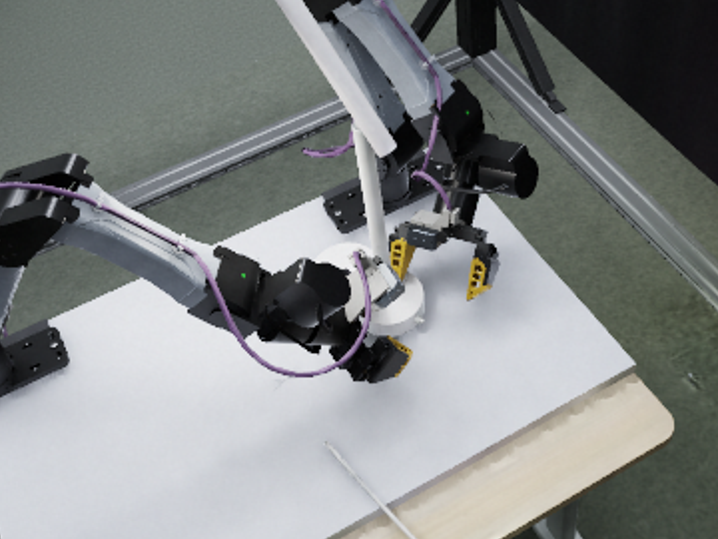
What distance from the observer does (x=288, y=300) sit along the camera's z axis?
1.130m

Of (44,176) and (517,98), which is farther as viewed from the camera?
(517,98)

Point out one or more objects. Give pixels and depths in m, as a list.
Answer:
- white desk lamp [365, 136]: 1.096 m

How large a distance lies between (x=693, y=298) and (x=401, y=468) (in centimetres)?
110.8

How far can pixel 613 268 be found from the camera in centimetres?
217.4

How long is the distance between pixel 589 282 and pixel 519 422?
97.1 centimetres

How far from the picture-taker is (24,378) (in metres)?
1.364

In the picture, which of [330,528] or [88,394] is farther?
[88,394]

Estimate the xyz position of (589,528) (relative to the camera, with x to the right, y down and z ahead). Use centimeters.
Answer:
(42.0, 46.8, 182.1)

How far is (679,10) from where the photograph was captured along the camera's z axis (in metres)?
1.797

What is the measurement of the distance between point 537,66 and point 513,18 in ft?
0.447

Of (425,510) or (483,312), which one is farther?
(483,312)

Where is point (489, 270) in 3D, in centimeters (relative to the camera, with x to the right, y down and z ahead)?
(17.3, 0.1, 129.9)

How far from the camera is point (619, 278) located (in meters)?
2.156

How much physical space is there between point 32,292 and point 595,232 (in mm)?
1309

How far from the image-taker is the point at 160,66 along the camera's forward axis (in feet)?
9.196

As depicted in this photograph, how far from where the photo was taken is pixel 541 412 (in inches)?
49.42

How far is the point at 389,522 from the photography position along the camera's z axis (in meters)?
1.212
